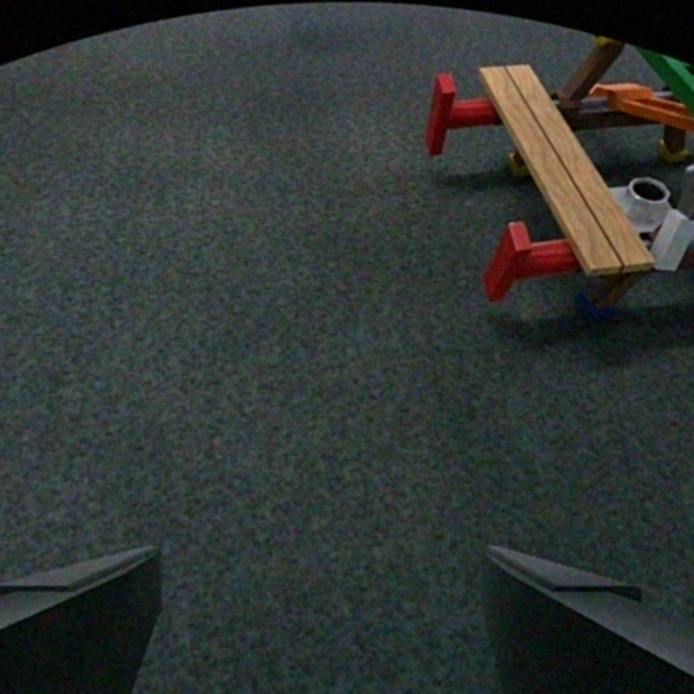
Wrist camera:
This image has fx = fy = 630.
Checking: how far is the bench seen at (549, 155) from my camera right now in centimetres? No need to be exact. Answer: 32 cm
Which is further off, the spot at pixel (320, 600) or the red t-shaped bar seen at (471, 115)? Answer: the red t-shaped bar seen at (471, 115)
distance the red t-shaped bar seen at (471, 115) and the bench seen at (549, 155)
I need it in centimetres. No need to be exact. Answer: 6 cm
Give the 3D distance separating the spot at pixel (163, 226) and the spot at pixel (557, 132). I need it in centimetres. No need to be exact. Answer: 23 cm
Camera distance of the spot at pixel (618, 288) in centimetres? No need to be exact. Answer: 32 cm
